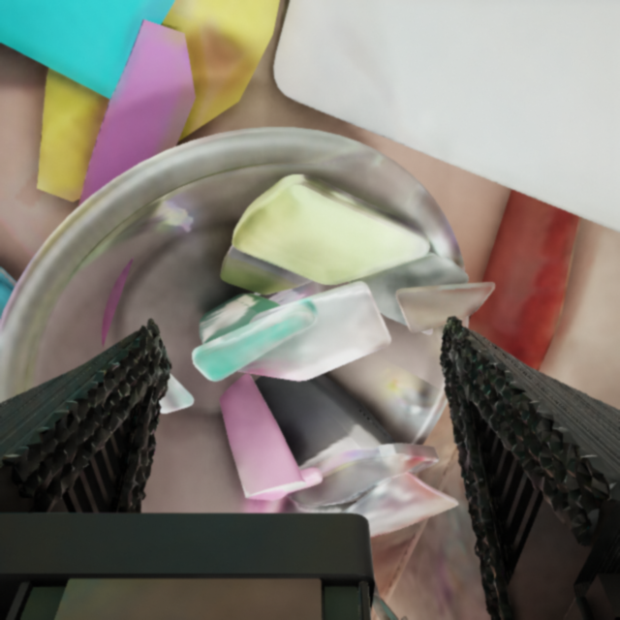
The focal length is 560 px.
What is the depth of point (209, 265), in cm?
21.3
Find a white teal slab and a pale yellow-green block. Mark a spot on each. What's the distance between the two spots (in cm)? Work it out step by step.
White teal slab: at (279, 350), depth ≈ 19.8 cm
Pale yellow-green block: at (308, 208), depth ≈ 17.7 cm
Difference in the image plane ≈ 4.7 cm
Depth difference = 19.8 − 17.7 = 2.1 cm
Distance = √(difference in the image plane² + depth difference²) = √(4.7² + 2.1²) = 5.1 cm
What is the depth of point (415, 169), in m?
0.241
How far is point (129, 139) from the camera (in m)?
0.176
